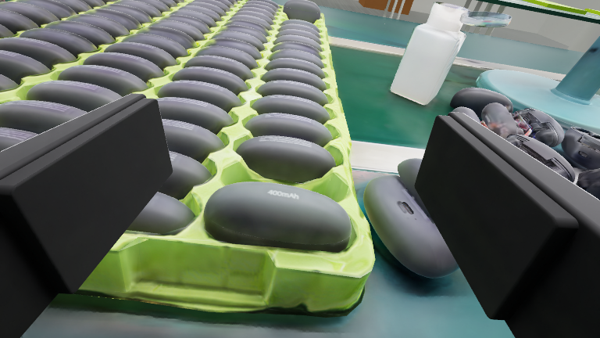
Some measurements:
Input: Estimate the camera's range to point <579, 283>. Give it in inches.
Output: 1.4
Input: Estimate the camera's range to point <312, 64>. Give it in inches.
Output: 11.7
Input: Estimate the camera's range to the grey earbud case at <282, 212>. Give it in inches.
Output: 4.5
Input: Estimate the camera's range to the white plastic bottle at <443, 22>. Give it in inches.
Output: 11.9
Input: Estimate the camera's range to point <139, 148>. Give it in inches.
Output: 2.5
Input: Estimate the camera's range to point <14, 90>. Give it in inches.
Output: 7.4
